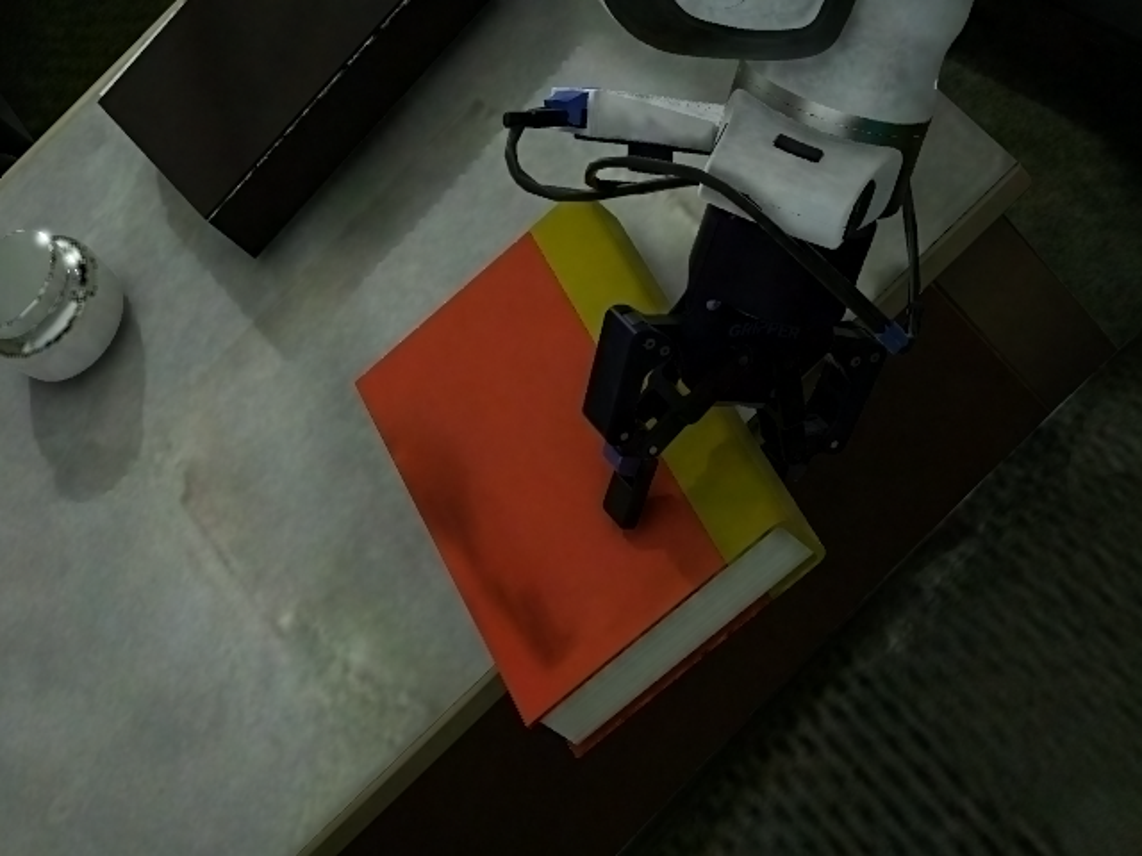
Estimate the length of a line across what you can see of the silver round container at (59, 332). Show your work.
Real size ≈ 7.8 cm
Edges: (38, 379), (96, 254)
Apparent size = √((96 − 38)² + (379 − 254)²) = 138 px
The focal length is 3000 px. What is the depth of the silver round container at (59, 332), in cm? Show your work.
Distance from the camera = focal length × real size ÷ apparent size = 3000 × 7.8 ÷ 138 = 169.6 cm
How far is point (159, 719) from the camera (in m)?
1.548
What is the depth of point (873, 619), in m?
1.387
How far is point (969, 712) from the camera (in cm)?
131.4
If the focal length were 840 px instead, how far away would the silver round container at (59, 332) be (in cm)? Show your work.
Distance from the camera = focal length × real size ÷ apparent size = 840 × 7.8 ÷ 138 = 47.5 cm
